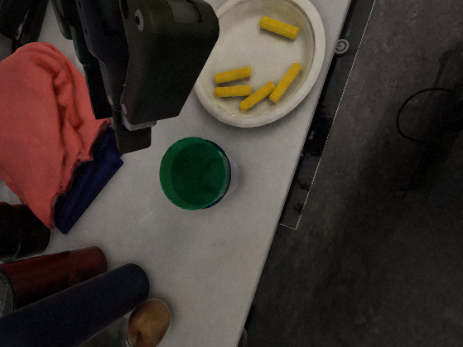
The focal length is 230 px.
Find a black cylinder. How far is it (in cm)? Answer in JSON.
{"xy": [1, 238], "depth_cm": 39.7}
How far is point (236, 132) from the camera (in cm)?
32.9
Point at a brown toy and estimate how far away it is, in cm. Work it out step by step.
Position in the image: (147, 330)
Edges: (132, 312), (164, 336)
Size in the image = √((164 - 132)² + (336 - 312)²) = 40 px
Physical size ≈ 5.9 cm
Depth = focal length × physical size / size in the image = 230 × 5.9 / 40 = 33.9 cm
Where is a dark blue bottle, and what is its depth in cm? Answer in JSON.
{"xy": [66, 310], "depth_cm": 26.6}
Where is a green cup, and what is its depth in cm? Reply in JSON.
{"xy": [198, 159], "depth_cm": 30.1}
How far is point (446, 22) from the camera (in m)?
0.93
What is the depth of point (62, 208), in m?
0.44
